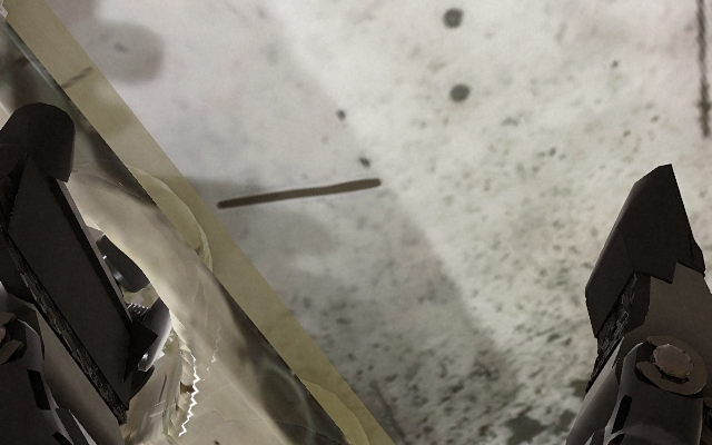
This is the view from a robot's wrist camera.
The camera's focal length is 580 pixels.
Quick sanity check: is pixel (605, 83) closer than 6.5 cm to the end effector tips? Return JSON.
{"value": false}

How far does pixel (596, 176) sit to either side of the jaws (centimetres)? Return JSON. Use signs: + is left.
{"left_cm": -9.6}

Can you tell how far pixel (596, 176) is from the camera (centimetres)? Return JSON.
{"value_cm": 23.5}

